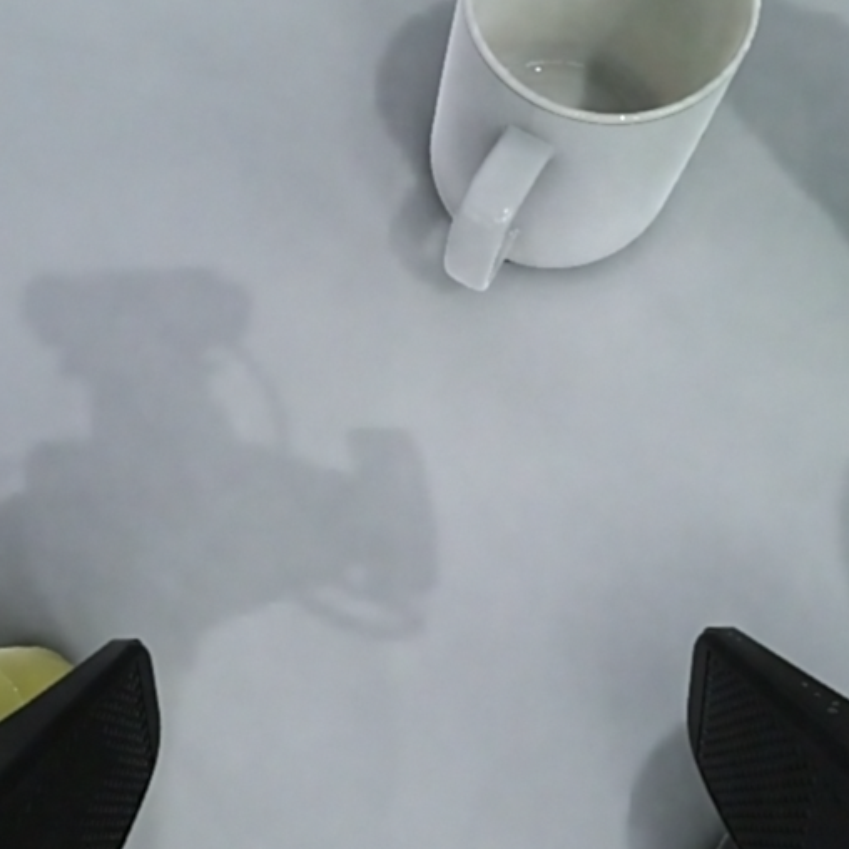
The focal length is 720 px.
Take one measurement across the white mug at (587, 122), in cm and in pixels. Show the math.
Real size: about 8.8 cm
Edge pixels: (434, 122), (708, 122)
Size in pixels = 708 - 434 = 274 px
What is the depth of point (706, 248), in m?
0.28
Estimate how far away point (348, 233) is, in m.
0.28
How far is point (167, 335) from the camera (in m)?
0.28
